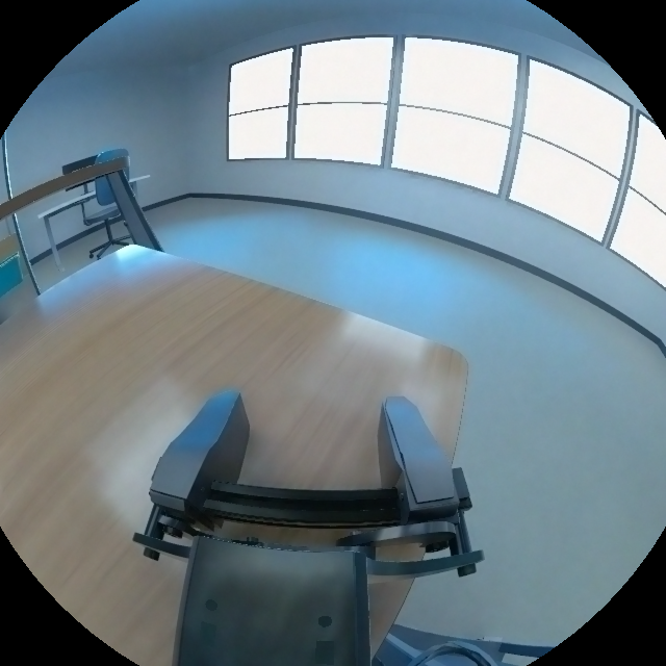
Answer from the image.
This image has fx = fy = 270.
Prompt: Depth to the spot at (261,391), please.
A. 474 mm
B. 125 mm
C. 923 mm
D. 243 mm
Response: B.

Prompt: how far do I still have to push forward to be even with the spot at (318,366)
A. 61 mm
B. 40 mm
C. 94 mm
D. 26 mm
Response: B.

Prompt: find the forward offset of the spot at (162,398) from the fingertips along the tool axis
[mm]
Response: 8 mm

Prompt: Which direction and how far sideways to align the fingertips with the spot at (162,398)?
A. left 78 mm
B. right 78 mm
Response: A.

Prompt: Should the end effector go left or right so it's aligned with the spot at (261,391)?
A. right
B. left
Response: B.

